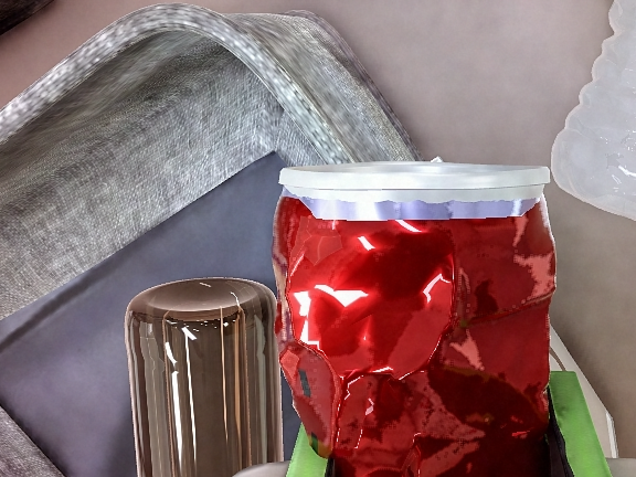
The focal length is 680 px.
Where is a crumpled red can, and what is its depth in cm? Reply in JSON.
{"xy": [414, 364], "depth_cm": 11.0}
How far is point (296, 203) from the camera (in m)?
0.114
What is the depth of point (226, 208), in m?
0.259
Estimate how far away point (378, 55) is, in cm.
24.8
